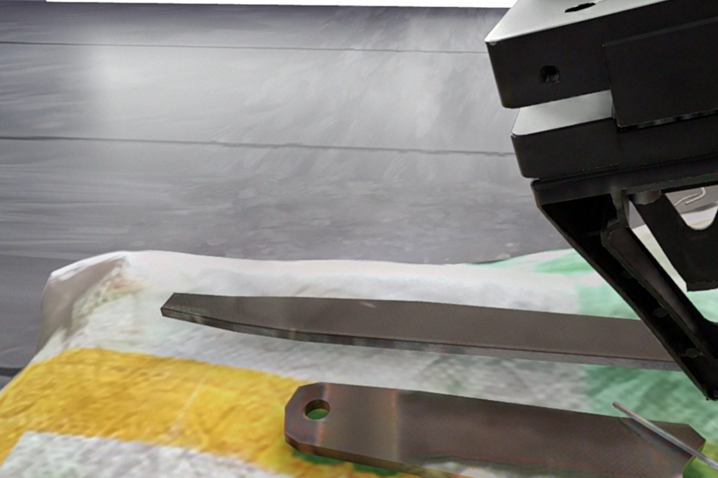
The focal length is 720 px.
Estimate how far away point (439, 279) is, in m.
0.319
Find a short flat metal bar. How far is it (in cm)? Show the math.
Position in the image: (432, 436)
Edge pixels: (284, 418), (684, 471)
Span in pixels = √((684 − 284)² + (471 − 418)²) = 403 px
Real span ≈ 13.2 cm
Distance from the camera = focal length × real span / span in pixels = 720 × 13.2 / 403 = 23.6 cm
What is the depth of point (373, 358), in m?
0.278
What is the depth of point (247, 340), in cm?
29.1
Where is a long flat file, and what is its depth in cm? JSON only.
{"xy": [421, 328], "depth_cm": 28.0}
